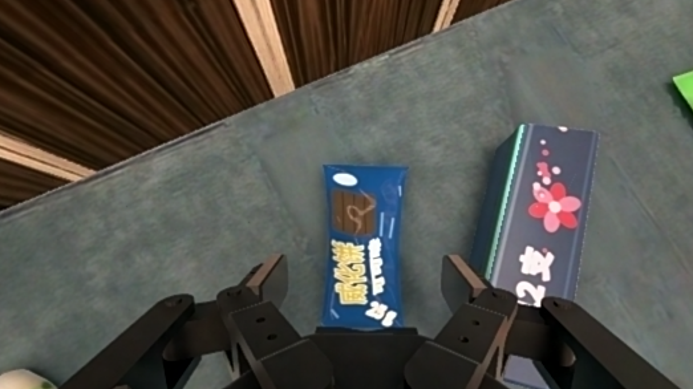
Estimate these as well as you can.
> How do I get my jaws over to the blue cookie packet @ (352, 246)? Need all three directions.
left 0.007 metres, up 0.005 metres and forward 0.022 metres
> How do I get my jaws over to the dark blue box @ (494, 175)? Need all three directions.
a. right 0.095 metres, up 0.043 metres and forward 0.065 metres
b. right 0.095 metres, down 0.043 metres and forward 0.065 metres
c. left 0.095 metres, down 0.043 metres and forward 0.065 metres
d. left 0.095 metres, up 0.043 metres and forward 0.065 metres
a
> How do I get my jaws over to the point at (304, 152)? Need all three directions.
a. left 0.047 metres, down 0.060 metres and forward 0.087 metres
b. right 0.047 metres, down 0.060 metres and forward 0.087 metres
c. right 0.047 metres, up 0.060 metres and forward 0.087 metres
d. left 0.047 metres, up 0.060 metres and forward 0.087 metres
d
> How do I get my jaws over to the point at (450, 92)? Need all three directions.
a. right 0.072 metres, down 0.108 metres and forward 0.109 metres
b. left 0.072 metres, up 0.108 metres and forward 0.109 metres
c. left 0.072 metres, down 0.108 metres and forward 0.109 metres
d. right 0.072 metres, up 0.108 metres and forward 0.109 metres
d
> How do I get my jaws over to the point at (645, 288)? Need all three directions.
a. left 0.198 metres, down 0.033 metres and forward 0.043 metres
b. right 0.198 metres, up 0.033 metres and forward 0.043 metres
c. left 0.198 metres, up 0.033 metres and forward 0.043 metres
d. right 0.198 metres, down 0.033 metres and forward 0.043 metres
d
